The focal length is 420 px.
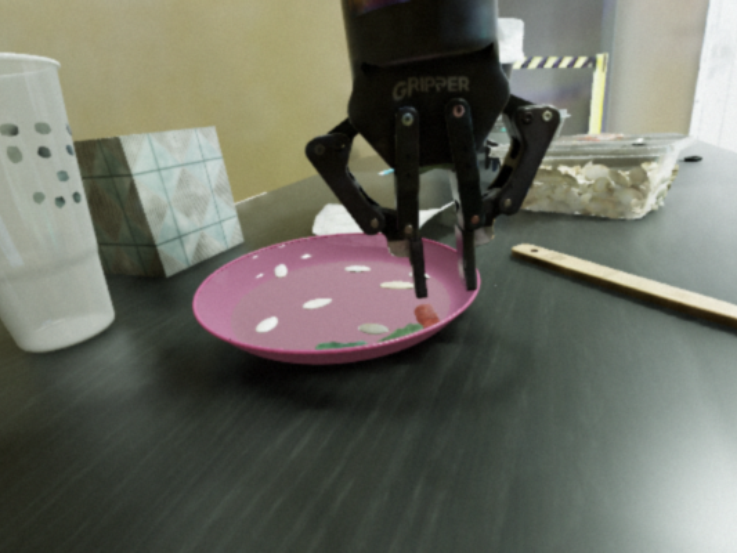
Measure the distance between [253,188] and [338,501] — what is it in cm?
73.3

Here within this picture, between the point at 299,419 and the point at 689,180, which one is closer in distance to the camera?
the point at 299,419

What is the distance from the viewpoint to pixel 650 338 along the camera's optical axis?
0.214 metres

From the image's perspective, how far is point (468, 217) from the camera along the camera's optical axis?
0.229 m

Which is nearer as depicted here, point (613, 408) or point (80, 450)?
point (613, 408)

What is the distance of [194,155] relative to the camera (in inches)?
16.92

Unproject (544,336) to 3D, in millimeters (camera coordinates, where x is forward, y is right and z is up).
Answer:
(229, 98, -33)

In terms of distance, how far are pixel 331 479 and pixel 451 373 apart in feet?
0.262

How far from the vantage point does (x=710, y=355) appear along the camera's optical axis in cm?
19.4

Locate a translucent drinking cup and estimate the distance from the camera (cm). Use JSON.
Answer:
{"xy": [36, 237], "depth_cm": 25.9}

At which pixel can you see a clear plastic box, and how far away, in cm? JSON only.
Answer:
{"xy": [582, 165], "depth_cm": 40.6}

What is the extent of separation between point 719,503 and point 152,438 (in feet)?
0.716

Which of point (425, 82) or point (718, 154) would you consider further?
point (718, 154)

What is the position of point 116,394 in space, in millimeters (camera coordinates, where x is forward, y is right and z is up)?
(232, -135, -64)

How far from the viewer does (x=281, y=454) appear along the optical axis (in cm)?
17.4

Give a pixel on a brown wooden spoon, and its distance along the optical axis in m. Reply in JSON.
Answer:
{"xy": [719, 313], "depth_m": 0.213}

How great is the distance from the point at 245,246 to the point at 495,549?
413 mm

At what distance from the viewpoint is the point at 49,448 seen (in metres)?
0.198

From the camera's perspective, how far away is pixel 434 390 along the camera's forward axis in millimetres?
198

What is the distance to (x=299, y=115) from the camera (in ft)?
3.095
